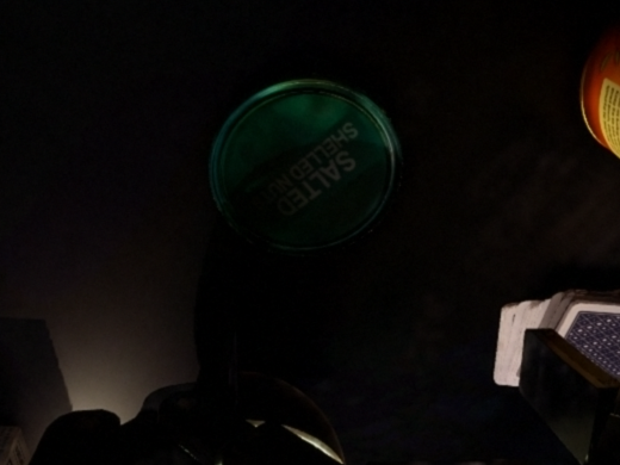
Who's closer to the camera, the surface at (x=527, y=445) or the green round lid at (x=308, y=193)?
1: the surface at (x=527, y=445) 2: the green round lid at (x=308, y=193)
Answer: 2: the green round lid at (x=308, y=193)
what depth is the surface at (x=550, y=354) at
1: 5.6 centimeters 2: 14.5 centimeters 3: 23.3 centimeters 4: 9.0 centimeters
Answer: 2: 14.5 centimeters
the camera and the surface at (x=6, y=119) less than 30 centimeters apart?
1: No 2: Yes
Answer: 2: Yes
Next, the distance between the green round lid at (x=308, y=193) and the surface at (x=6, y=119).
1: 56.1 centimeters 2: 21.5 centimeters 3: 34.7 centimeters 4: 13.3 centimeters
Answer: 4: 13.3 centimeters
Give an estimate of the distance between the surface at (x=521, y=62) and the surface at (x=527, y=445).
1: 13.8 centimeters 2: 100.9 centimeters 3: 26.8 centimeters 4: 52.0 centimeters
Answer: 3: 26.8 centimeters
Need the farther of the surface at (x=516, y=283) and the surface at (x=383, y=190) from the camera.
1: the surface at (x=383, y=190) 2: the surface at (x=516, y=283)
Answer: 2: the surface at (x=516, y=283)
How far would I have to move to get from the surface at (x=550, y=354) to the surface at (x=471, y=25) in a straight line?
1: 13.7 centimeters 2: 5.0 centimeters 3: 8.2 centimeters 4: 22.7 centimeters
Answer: 1: 13.7 centimeters
